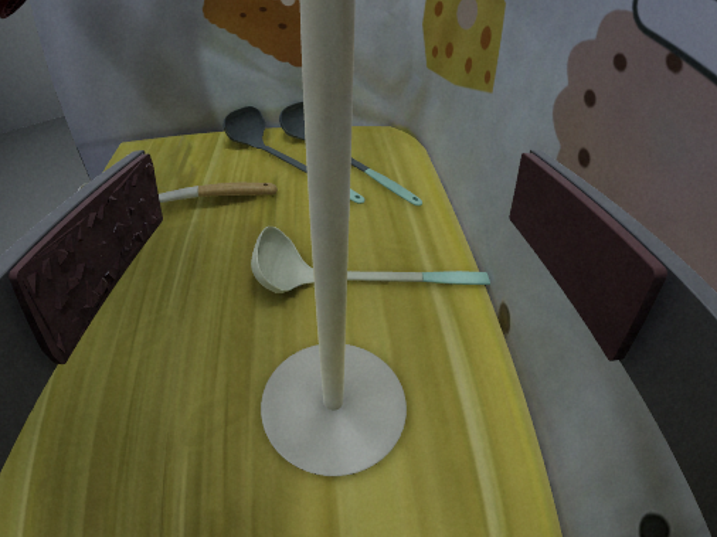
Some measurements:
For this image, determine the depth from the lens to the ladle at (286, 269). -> Approximately 48.2 centimeters.
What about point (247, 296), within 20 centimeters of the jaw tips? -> No.
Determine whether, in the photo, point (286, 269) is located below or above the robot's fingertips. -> Below.
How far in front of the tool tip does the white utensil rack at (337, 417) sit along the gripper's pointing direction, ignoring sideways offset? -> Approximately 12.2 centimeters.
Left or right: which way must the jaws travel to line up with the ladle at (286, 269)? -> Left.
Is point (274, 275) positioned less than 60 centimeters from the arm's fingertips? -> Yes.
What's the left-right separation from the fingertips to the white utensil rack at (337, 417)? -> Left 0.2 centimeters.
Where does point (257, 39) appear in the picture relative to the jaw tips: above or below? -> Above.
